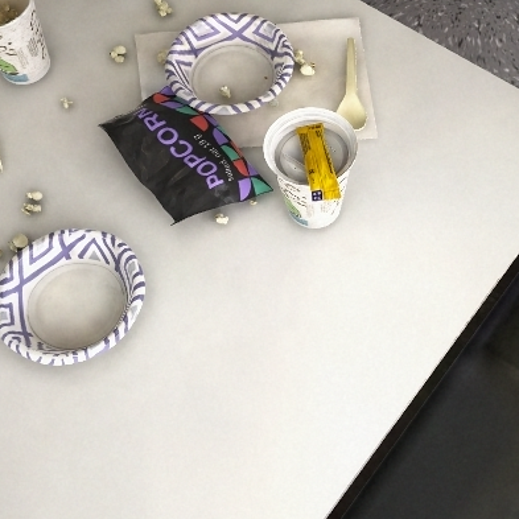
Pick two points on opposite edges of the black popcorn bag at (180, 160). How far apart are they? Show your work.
Physical size ≈ 11.1 cm
Opposite edges: (145, 187), (224, 129)
Size in the image = √((224 − 145)² + (187 − 129)²) = 98 px
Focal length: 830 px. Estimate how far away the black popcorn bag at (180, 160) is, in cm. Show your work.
Depth = focal length × physical size ÷ size in the image = 830 × 11.1 ÷ 98 = 94.0 cm
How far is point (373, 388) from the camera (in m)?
0.828
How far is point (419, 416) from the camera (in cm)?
108.5
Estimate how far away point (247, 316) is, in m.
0.865
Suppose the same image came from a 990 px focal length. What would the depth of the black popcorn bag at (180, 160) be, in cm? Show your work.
Depth = focal length × physical size ÷ size in the image = 990 × 11.1 ÷ 98 = 112.1 cm
